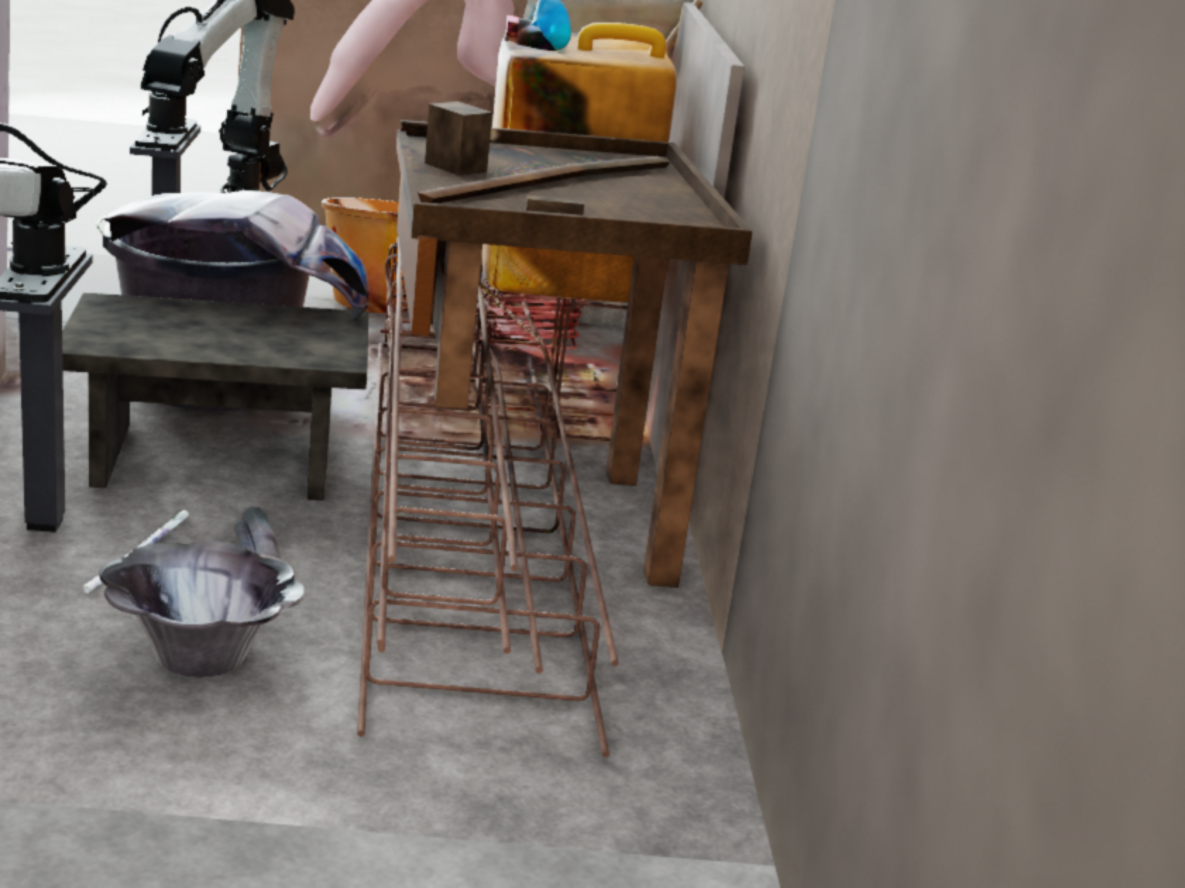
> How wide must the gripper open to fit around the rectangular block seen at x=460, y=155, in feet?
0.3
> Which is more close to camera, the wooden plank seen at x=508, y=183 or the rusty rebar grid seen at x=394, y=486?
rusty rebar grid
> If I drew a straight line from the rectangular block seen at x=460, y=155 to the rusty rebar grid seen at x=394, y=486, how long would it be, in feet?
1.8
